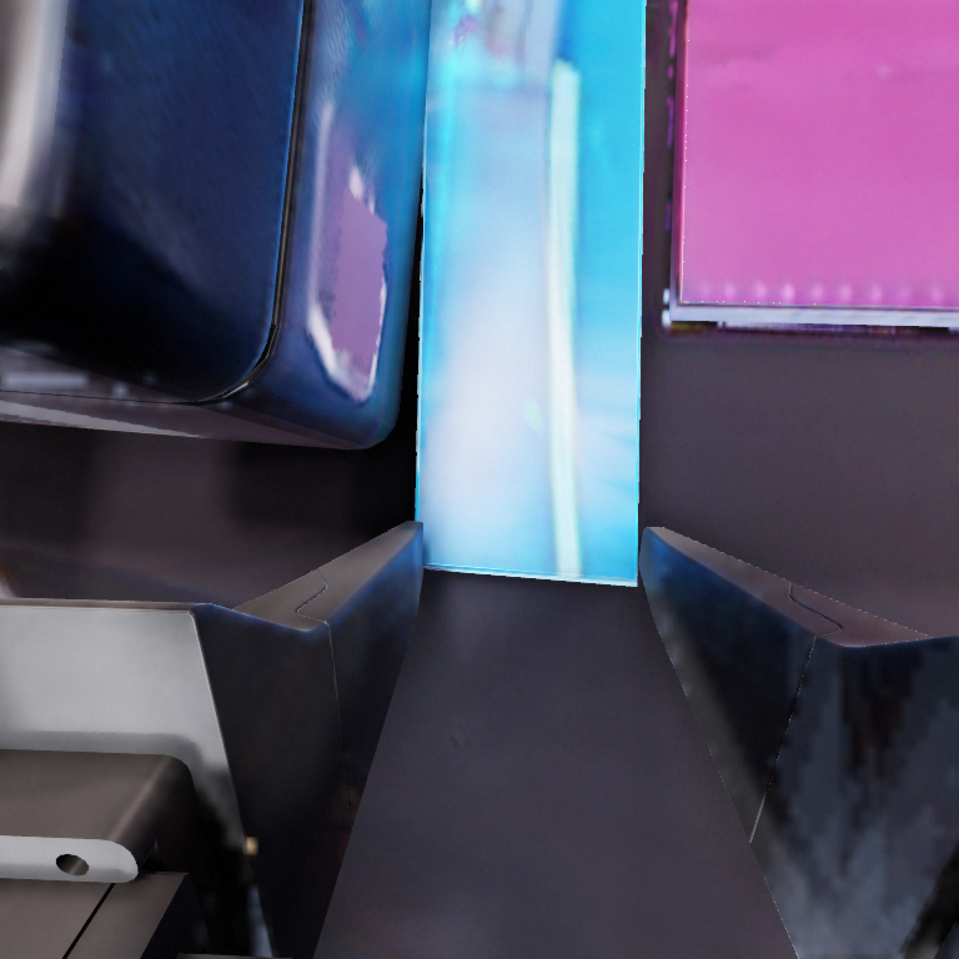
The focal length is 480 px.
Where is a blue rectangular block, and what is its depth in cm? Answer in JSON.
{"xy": [488, 433], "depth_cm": 11.0}
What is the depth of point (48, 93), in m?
0.03
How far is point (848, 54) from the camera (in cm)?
10.8
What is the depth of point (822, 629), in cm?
6.0
